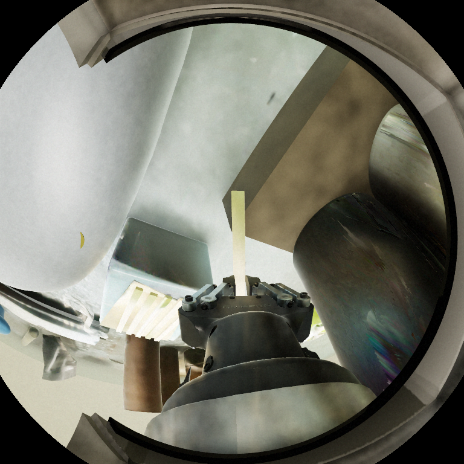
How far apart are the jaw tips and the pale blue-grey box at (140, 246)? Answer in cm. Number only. 21.3
